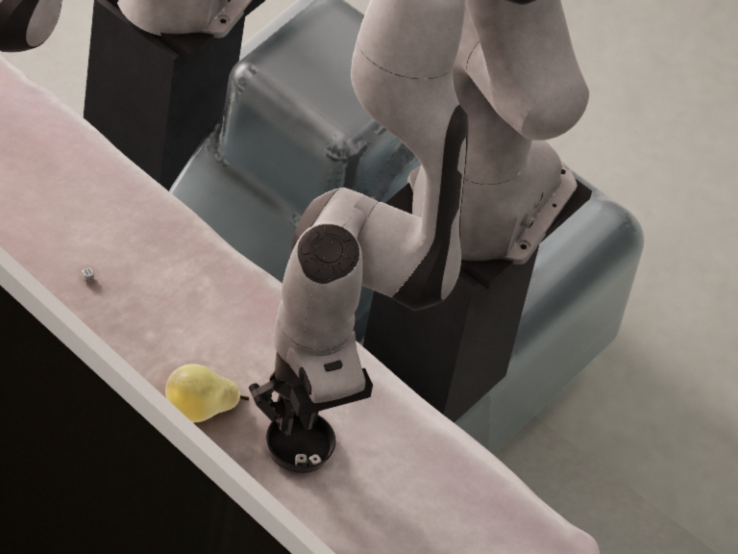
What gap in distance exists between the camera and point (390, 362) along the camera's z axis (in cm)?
492.7

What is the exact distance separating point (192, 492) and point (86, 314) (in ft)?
4.195

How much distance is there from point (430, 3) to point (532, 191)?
624mm

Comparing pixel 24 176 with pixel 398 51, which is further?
pixel 24 176

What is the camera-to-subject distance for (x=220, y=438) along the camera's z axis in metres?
4.514

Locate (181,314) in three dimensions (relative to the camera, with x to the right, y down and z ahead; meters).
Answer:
(-0.227, 0.046, 4.612)

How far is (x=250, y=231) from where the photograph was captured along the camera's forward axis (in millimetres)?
4929

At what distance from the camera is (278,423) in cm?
448.6

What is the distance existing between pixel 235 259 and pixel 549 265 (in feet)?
2.051

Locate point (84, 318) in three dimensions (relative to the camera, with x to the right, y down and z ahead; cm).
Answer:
(-34.3, 5.0, 459.1)

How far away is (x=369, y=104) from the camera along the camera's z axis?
4178mm

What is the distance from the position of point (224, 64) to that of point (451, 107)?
84.7 centimetres

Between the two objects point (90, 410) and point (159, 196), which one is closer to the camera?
point (90, 410)

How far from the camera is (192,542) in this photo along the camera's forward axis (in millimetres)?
3394

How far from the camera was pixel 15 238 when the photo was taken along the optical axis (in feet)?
15.263

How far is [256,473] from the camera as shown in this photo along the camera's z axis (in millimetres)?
4487

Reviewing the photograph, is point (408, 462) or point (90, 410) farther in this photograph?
point (408, 462)
